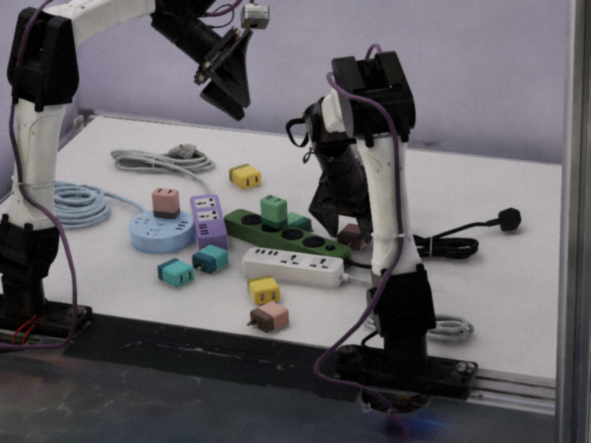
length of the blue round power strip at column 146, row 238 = 0.11 m
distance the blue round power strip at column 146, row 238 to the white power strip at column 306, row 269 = 0.29 m
